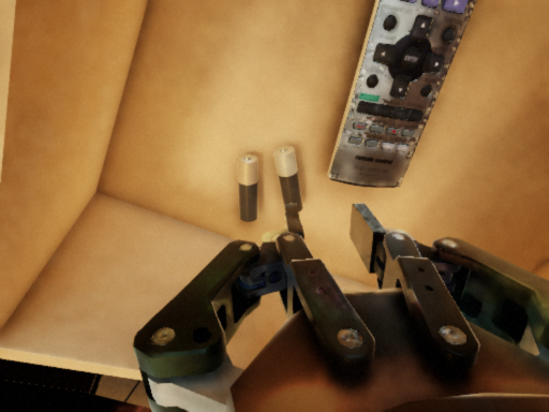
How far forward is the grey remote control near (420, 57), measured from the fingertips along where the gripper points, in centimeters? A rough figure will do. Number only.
2
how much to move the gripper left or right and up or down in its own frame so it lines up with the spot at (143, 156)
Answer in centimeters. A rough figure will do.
left by 11, up by 3
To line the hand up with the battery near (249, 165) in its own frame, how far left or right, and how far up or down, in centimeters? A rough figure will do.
left by 4, up by 2
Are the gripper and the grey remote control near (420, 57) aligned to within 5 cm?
Nope.
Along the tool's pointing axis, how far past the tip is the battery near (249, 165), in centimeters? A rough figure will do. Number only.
4
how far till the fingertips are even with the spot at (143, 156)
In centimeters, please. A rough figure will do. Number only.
5
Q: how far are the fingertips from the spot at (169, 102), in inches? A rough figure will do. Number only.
5
